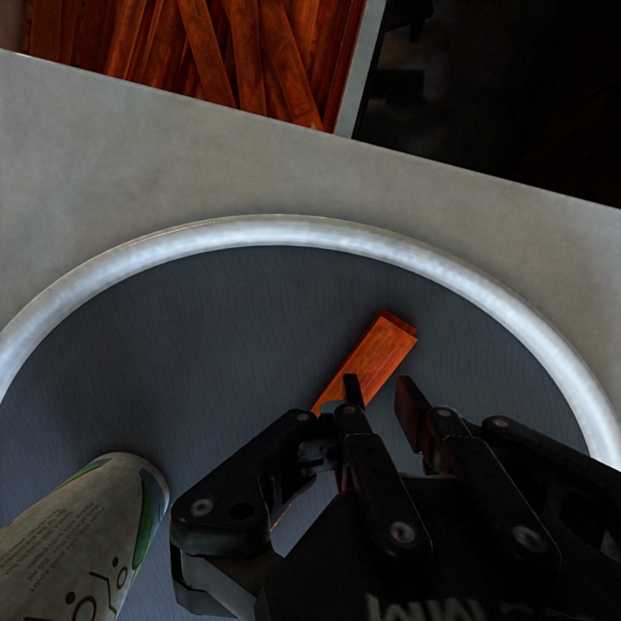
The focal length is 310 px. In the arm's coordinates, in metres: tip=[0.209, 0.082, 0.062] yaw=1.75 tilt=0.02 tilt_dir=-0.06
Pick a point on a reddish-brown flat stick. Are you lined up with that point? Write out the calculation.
Reddish-brown flat stick: pixel (128, 20)
Spot straight below the gripper: (371, 383)
Error right in the picture ≈ -0.214 m
Error up in the picture ≈ 0.279 m
Picture right, in the arm's axes = (cos(yaw), sin(yaw)) = (cos(1.75), sin(1.75)) = (-0.178, 0.984)
Picture up, in the arm's axes = (-sin(yaw), cos(yaw)) = (-0.984, -0.178)
Move = error right × picture right + error up × picture up = -0.214 × (-0.178, 0.984) + 0.279 × (-0.984, -0.178) = (-0.236, -0.260) m
Target = tip + move = (0.209, 0.082) + (-0.236, -0.260) = (-0.027, -0.178) m
Length of the move = √((-0.236)² + (-0.260)²) = 0.351 m
Lined up (within 0.02 m)? 0.351 ≥ 0.02, so no
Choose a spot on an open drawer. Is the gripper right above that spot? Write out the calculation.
Open drawer: pixel (375, 11)
Spot straight below the gripper: (371, 383)
Error right in the picture ≈ 0.006 m
Error up in the picture ≈ 0.244 m
Picture right, in the arm's axes = (cos(yaw), sin(yaw)) = (cos(1.75), sin(1.75)) = (-0.178, 0.984)
Picture up, in the arm's axes = (-sin(yaw), cos(yaw)) = (-0.984, -0.178)
Move = error right × picture right + error up × picture up = 0.006 × (-0.178, 0.984) + 0.244 × (-0.984, -0.178) = (-0.241, -0.038) m
Target = tip + move = (0.209, 0.082) + (-0.241, -0.038) = (-0.032, 0.044) m
Length of the move = √((-0.241)² + (-0.038)²) = 0.244 m
Lined up (within 0.02 m)? 0.244 ≥ 0.02, so no
